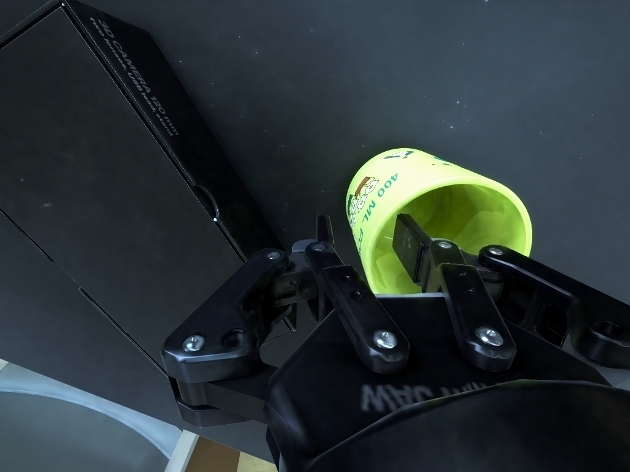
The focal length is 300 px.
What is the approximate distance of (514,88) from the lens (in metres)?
0.212

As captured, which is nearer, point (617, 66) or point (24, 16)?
point (24, 16)

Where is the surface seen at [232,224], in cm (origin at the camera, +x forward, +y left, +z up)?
(17.8, 4.9, 0.7)

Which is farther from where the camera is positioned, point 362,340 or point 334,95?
point 334,95

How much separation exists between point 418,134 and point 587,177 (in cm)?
14.5

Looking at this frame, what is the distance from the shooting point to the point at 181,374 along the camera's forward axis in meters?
0.075

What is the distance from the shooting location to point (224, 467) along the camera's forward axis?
4.289 feet

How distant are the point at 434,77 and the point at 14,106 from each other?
0.235 metres

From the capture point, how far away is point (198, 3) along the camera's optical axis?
187 mm

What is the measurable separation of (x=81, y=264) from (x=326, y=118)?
0.587ft

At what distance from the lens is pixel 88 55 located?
0.132 metres

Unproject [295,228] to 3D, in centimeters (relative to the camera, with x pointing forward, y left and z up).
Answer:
(25.1, 1.6, 0.6)

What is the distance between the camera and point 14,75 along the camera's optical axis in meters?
0.134

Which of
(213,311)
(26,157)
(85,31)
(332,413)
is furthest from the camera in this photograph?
(26,157)

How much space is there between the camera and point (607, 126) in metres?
0.225

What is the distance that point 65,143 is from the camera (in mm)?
146

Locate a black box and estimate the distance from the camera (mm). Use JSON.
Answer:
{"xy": [152, 79], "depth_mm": 166}

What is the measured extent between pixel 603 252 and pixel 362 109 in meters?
0.252
